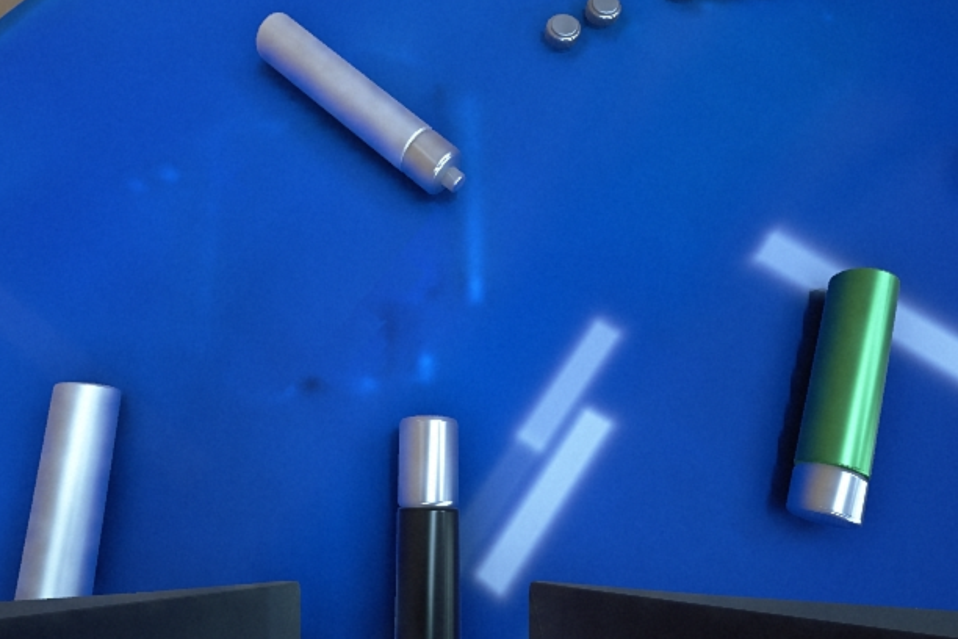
[INFO] forward fingertip travel left to the black torch at pixel <434, 494>: 27 mm
[INFO] left/right shift for the black torch at pixel <434, 494>: Right 4 mm
[INFO] the torch at pixel <296, 44> offset from fingertips: Left 30 mm; up 118 mm; forward 57 mm
[INFO] jaw alignment to the point at <703, 343>: Right 68 mm; up 42 mm
[INFO] tool-frame planar end effector move to the point at <118, 276>: Left 73 mm; up 59 mm
[INFO] claw alignment to the point at <321, 97>: Left 24 mm; up 105 mm
[INFO] vertical error from the gripper axis to the black torch at pixel <434, 494>, wrist view: Up 12 mm
[INFO] TCP to the point at <321, 97> along tool axis: 57 mm
